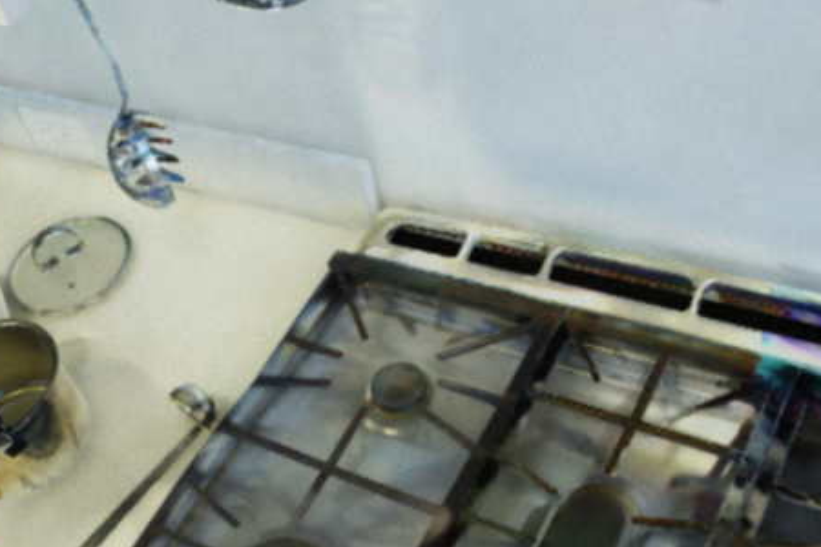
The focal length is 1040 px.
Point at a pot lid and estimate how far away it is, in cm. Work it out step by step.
Position in the image: (46, 272)
Opposite edges: (9, 295), (129, 235)
Apparent size = √((129 - 9)² + (295 - 235)²) = 134 px
Physical size ≈ 17.3 cm
Distance = focal length · physical size / apparent size = 1040 · 17.3 / 134 = 134.3 cm
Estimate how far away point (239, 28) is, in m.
1.13
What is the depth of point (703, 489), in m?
0.95
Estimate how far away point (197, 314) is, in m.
1.25
